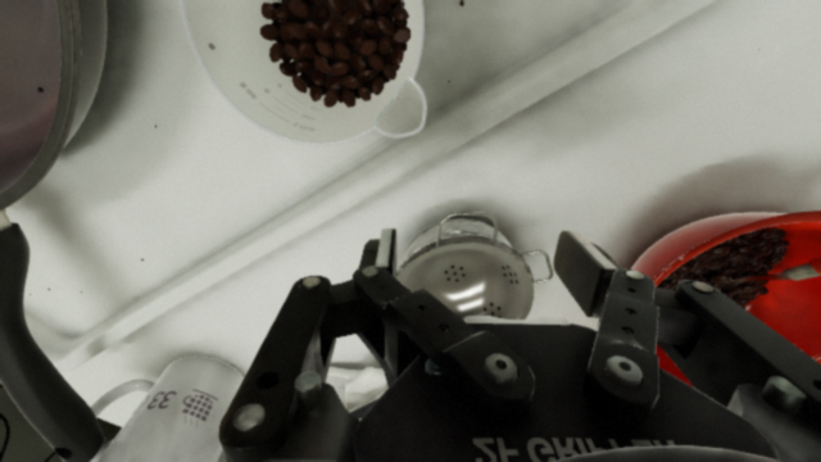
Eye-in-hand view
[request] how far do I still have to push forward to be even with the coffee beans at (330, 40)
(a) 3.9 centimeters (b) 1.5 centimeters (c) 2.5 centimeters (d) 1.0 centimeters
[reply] a
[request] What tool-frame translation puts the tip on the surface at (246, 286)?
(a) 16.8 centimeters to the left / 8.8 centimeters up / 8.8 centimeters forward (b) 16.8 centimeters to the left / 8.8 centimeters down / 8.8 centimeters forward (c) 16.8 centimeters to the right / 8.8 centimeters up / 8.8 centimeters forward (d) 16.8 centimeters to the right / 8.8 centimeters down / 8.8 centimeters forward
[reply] b
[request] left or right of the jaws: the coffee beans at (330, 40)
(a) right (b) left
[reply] b
